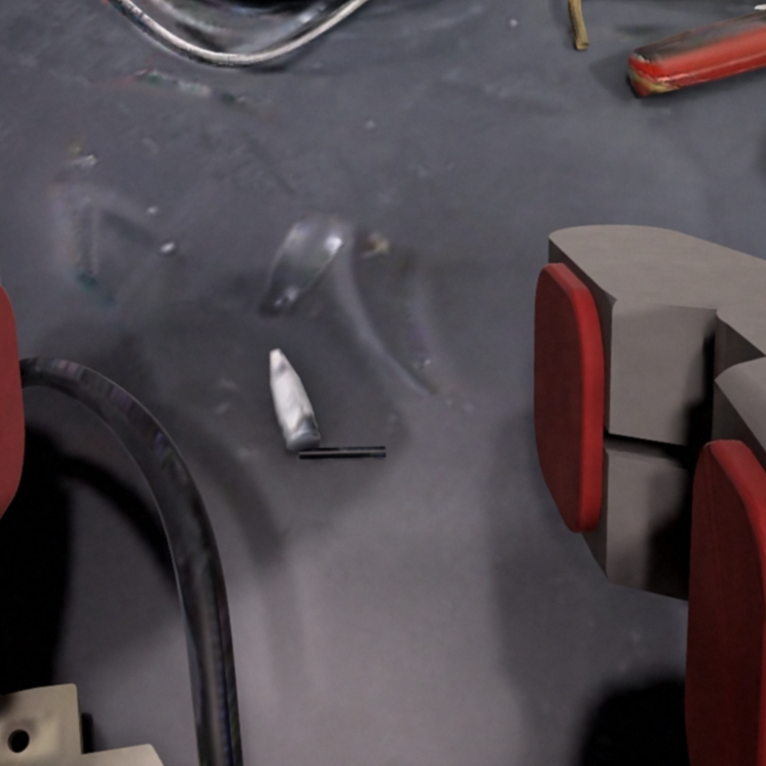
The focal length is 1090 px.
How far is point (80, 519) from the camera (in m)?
0.207
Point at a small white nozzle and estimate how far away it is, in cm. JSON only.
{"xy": [297, 411], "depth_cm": 20.9}
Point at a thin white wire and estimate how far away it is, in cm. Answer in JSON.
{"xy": [196, 53], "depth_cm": 26.2}
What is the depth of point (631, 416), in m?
0.121
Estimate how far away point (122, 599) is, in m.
0.199
